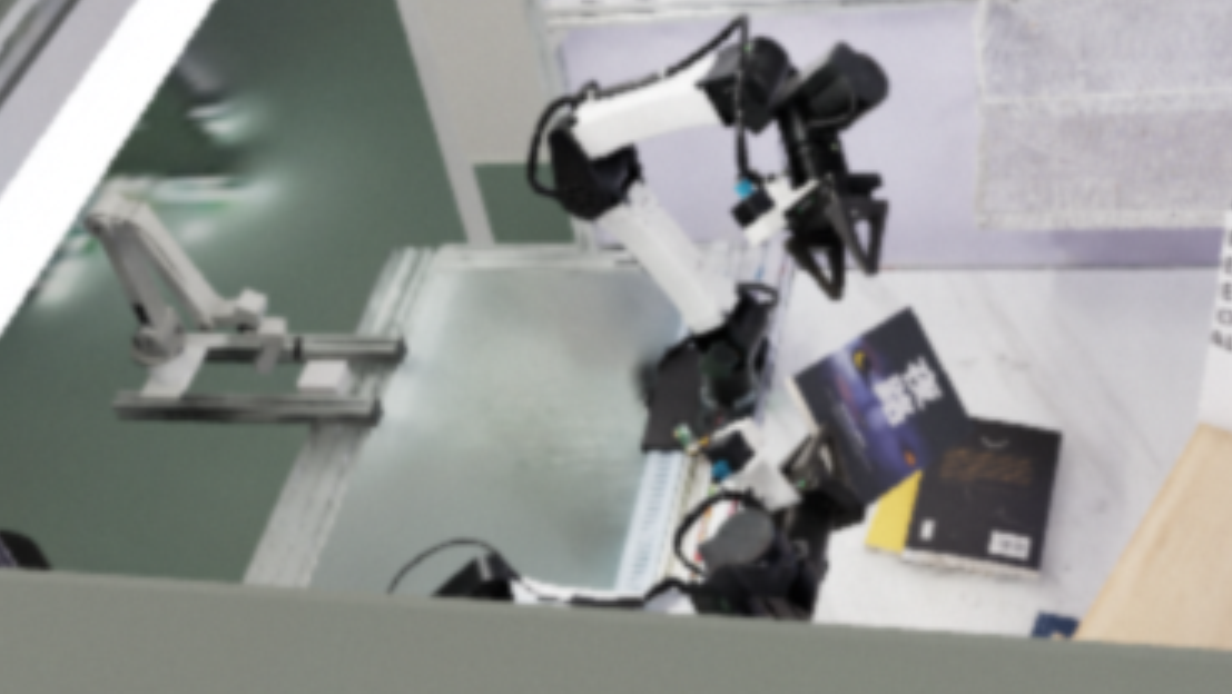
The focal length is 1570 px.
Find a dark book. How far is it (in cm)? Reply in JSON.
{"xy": [876, 408], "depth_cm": 153.5}
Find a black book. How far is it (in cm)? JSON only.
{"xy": [993, 488], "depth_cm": 176.1}
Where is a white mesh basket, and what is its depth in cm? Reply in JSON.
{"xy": [1186, 88], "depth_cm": 173.9}
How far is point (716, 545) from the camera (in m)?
1.357
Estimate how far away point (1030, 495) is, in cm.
175.0
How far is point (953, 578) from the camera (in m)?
1.728
